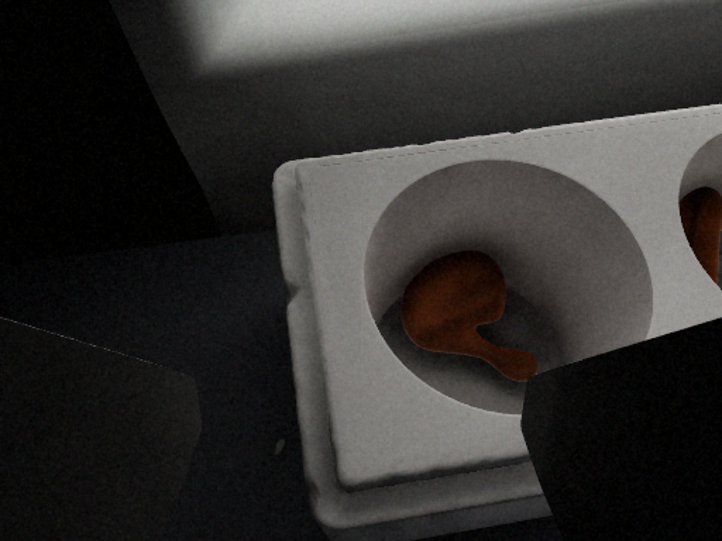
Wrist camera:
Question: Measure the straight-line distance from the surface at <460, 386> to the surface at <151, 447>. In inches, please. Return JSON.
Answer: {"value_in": 8.8}

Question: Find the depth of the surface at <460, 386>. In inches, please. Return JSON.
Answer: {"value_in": 11.5}

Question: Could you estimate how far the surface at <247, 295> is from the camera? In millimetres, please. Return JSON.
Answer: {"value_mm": 347}

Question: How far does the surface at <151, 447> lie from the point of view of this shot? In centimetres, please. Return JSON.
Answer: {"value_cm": 8.6}

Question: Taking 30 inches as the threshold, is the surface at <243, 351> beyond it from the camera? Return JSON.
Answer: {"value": false}

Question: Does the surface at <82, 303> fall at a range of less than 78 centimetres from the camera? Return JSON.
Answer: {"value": true}

